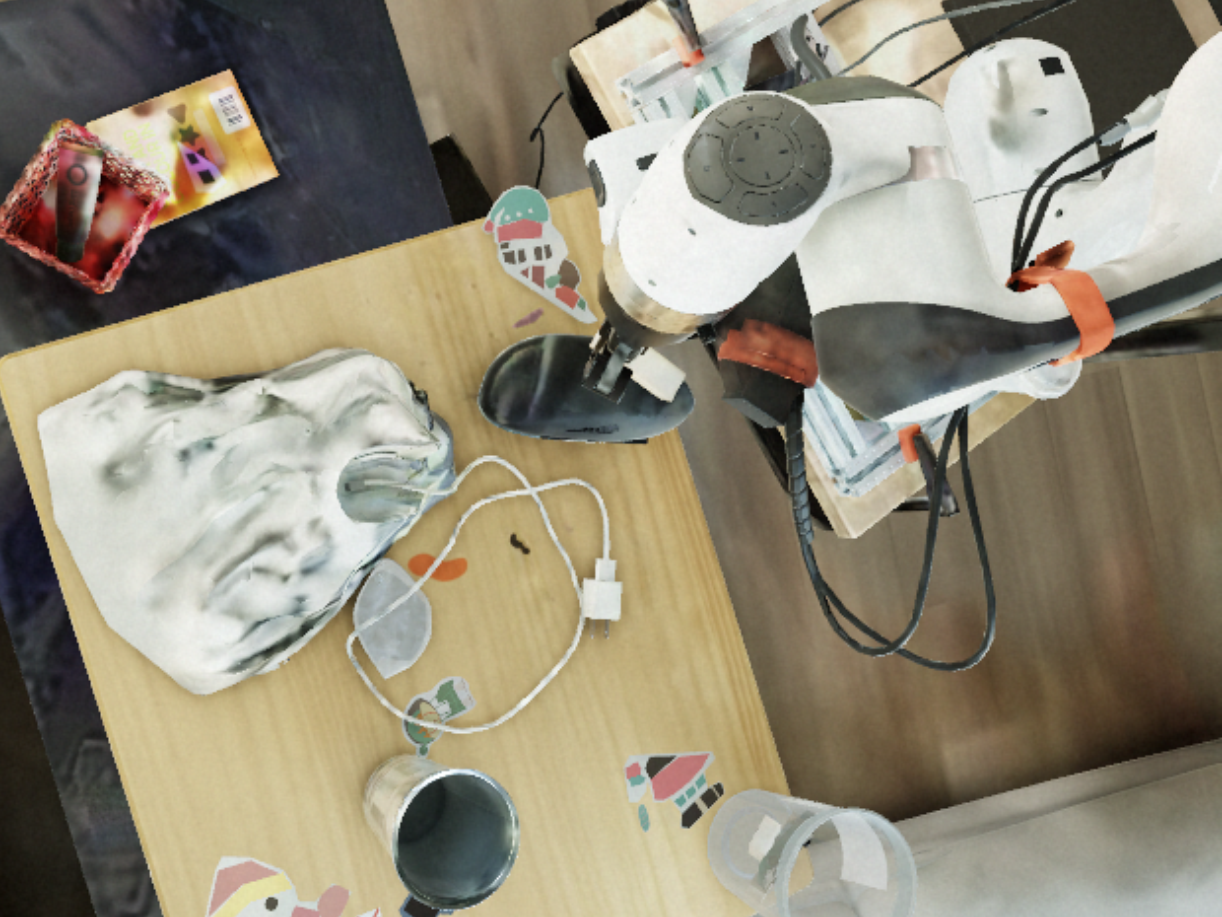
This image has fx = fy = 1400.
Query: Distance, the clear plastic container near column 751, row 846 to the silver metal cup near column 454, row 850?
Result: About 9.2 inches
Query: How wide is the silver metal cup, for grasping purposes?
Result: About 3.5 inches
Query: So how far is the red basket near column 111, row 239 from the tube near column 77, row 158?
Result: About 4.5 inches
